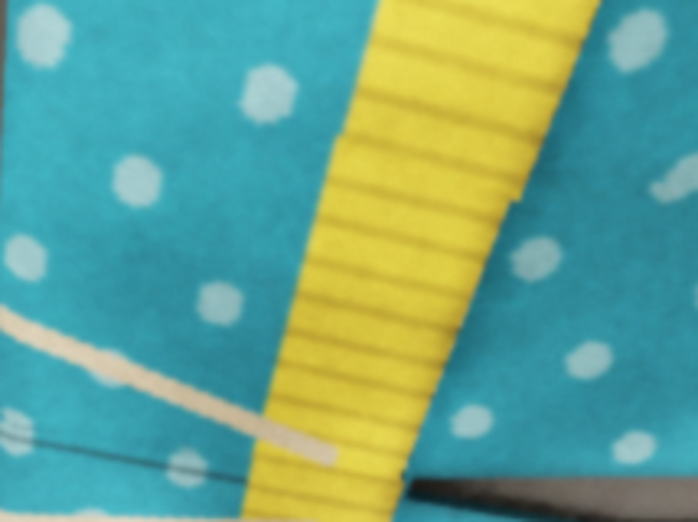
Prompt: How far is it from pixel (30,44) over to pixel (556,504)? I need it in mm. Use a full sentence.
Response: Measured in 3D, the distance from pixel (30,44) to pixel (556,504) is 143 millimetres.

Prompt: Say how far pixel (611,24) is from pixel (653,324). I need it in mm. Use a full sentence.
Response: The segment joining pixel (611,24) and pixel (653,324) has a length of 55 millimetres.

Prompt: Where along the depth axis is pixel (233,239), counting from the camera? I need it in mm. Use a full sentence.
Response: Pixel (233,239) is at a depth of 105 millimetres.

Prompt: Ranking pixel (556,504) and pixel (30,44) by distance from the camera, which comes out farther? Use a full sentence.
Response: Looking at pixel (556,504) and pixel (30,44), the one further back is pixel (556,504).

